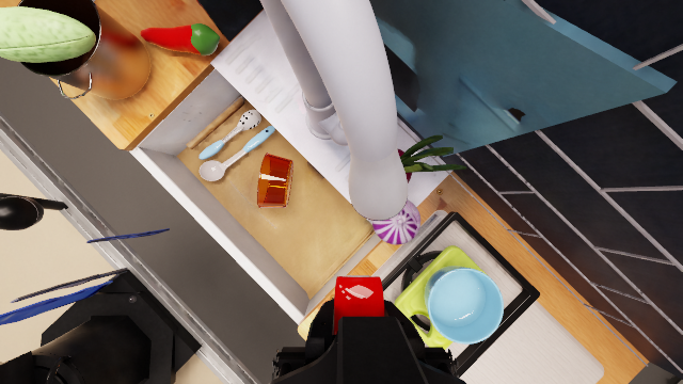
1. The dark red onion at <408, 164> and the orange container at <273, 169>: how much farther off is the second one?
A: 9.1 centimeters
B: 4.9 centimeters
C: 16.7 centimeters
A
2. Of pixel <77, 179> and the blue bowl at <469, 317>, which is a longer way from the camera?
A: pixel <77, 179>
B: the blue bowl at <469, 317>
A
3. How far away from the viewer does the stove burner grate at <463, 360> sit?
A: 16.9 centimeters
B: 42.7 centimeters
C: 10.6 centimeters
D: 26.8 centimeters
D
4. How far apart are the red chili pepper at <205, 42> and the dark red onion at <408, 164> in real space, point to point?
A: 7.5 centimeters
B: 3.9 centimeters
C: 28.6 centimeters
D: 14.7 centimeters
C
